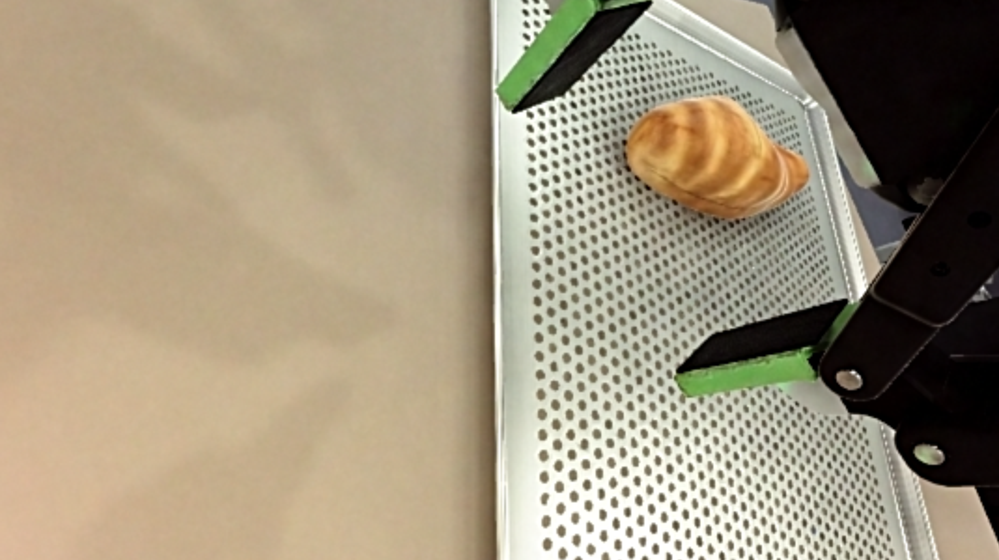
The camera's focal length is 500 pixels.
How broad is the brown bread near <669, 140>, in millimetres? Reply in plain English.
Somewhere near 60 millimeters.
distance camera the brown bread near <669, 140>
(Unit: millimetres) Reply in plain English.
Around 257 millimeters.
